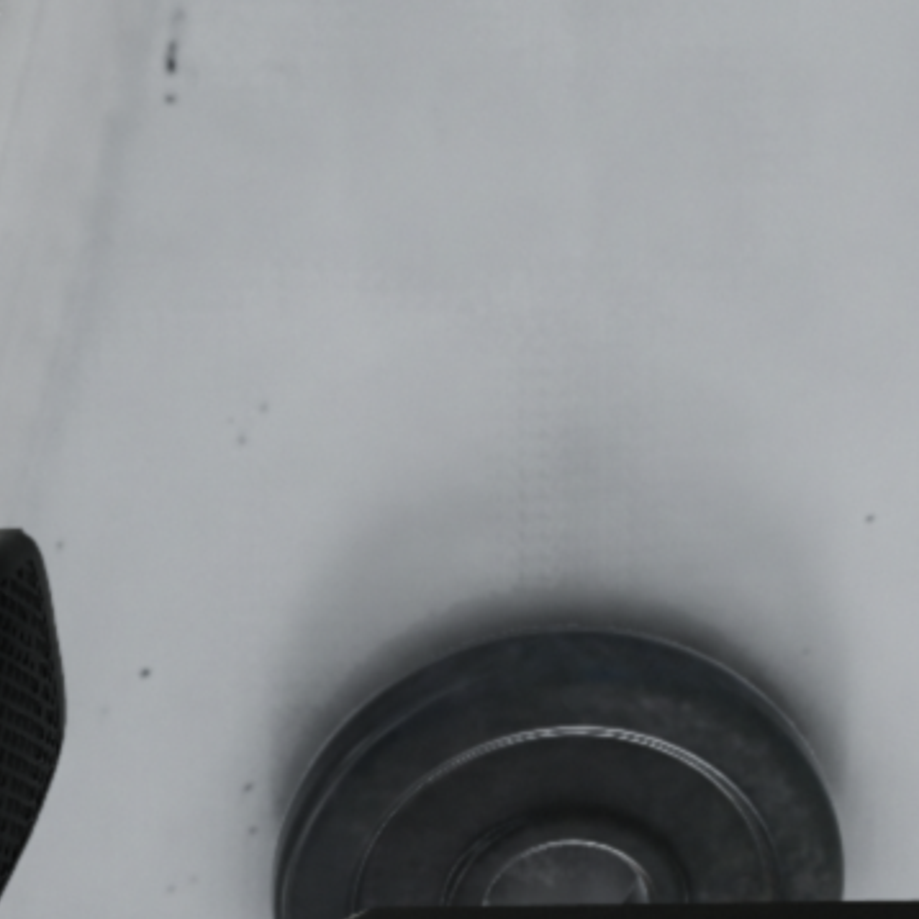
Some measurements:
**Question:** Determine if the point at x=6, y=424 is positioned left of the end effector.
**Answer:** yes

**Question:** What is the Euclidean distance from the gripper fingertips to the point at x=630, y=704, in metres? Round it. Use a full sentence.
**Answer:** From the end effector fingertips to the point at x=630, y=704 it is 0.10 metres.

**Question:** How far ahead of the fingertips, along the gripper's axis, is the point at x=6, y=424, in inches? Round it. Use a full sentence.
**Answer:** Ignoring sideways offset, the point at x=6, y=424 is ahead of the fingertips along the approach axis by 3 inches.

